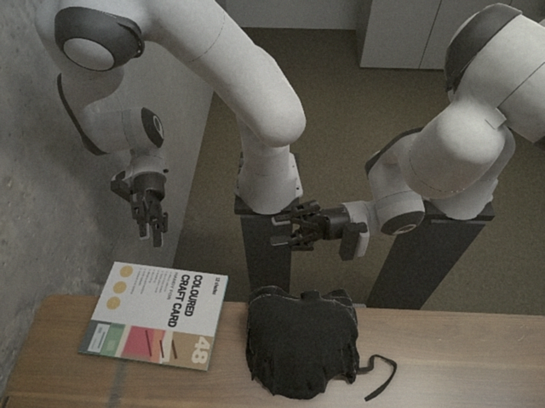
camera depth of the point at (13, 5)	80.0 centimeters
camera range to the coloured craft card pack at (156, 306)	90.9 centimeters
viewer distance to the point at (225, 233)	205.3 centimeters
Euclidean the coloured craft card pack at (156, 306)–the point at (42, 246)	30.0 centimeters
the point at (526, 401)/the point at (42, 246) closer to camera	the point at (526, 401)
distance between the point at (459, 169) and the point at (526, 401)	56.9 centimeters
